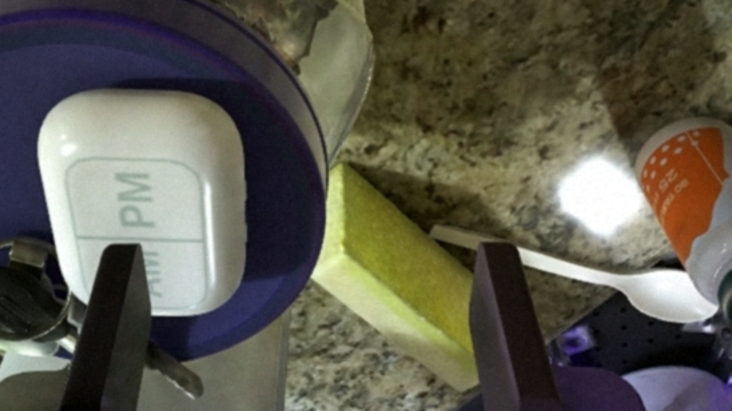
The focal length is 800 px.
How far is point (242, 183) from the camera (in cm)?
17.8
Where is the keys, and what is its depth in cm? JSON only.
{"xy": [15, 292], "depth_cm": 19.9}
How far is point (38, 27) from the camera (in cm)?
17.0
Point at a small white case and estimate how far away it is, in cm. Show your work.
Pixel: (172, 144)
Edge pixels: (47, 202), (244, 202)
Size in the image = 244 − 47 = 197 px
True size ≈ 4.3 cm
Distance from the camera = focal length × true size / size in the image = 800 × 4.3 / 197 = 17.5 cm
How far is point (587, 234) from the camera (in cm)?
42.9
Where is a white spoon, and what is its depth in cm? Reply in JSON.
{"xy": [679, 302], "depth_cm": 45.5}
